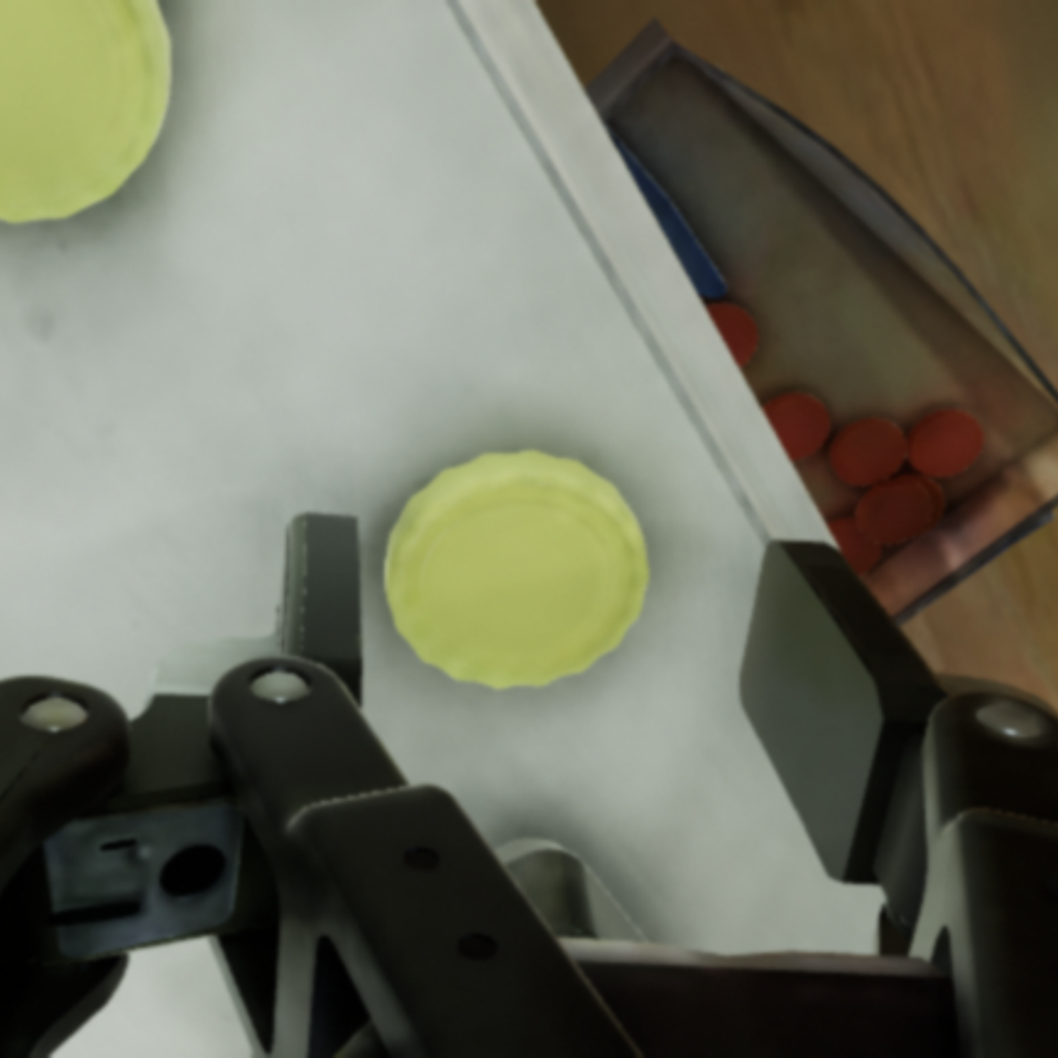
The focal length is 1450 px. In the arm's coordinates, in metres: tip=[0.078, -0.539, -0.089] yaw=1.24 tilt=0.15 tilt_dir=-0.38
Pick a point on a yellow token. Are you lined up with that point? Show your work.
Yellow token: at (510, 544)
Going straight down, the gripper lands at: (539, 566)
Gap right in the image: about -0.003 m
Gap up in the image: about 0.003 m
Image right, in the arm's axes = (cos(yaw), sin(yaw)) = (cos(1.24), sin(1.24)) = (0.325, 0.946)
Image up, in the arm's axes = (-sin(yaw), cos(yaw)) = (-0.946, 0.325)
Move = gap right * image right + gap up * image up = -0.003 * (0.325, 0.946) + 0.003 * (-0.946, 0.325) = (-0.004, -0.002) m
Target = tip + move = (0.078, -0.539) + (-0.004, -0.002) = (0.074, -0.541) m
Distance to move = sqrt((-0.004)^2 + (-0.002)^2) = 0.004 m
Lined up (within 0.02 m)? 0.004 < 0.02, so yes
